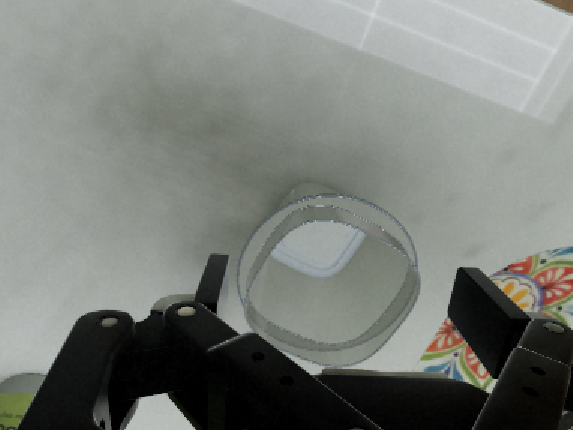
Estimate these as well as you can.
Operator: I need to know: is the clear plastic cup at [318, 307] over 0.14 m from the camera? Return a boolean.
Robot: True
Operator: Would the surface at [177, 68] be more than 0.1 m from the camera in this shot? Return a boolean.
Robot: True
Operator: Who's closer to the camera, the surface at [21, 280] or the surface at [263, 108]?
Robot: The surface at [263, 108].
Operator: How far off is the surface at [71, 78] from whoever took this picture? [m]
Robot: 0.191 m.
Operator: how far behind the surface at [273, 364], depth-wise, is the surface at [17, 206]? [m]
Robot: 0.129 m.
Operator: Depth estimate for the surface at [509, 385], please. [m]
Robot: 0.084 m.
Operator: I need the actual distance from the surface at [17, 206] to the clear plastic cup at [318, 307], not the on-screen one. [m]
Robot: 0.162 m.
Operator: Checking: how far is the surface at [177, 68] from the surface at [273, 364]? [m]
Robot: 0.151 m.
